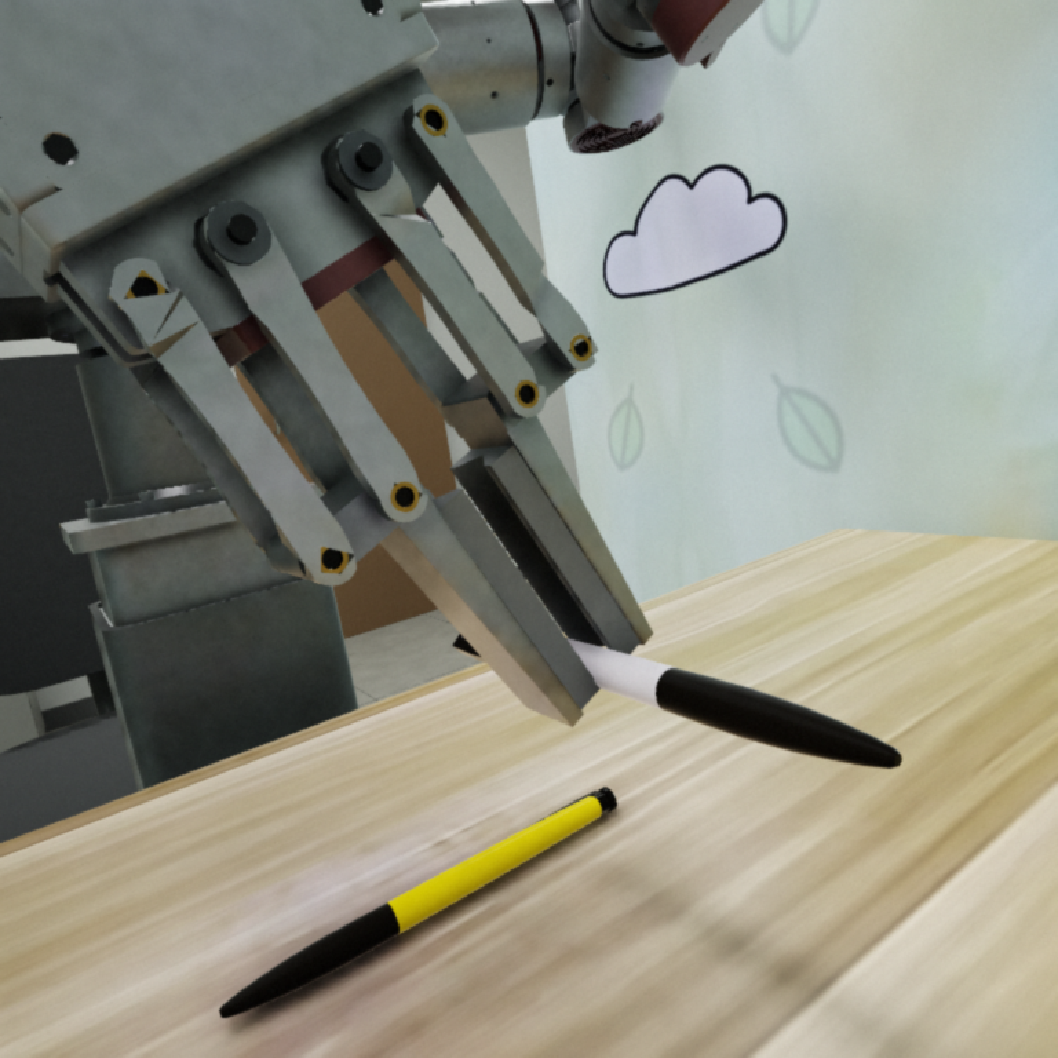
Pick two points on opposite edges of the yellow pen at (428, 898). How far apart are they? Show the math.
Actual span ≈ 14.0 cm
Opposite edges: (220, 1014), (614, 795)
Span in the image = √((614 - 220)² + (1014 - 795)²) = 451 px
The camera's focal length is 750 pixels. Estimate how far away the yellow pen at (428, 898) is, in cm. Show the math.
Depth = focal length × actual span / span in the image = 750 × 14.0 / 451 = 23.3 cm
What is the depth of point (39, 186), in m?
0.108
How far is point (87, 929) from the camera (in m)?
0.263
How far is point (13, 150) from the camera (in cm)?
10.6
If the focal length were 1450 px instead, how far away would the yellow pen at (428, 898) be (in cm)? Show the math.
Depth = focal length × actual span / span in the image = 1450 × 14.0 / 451 = 45.0 cm
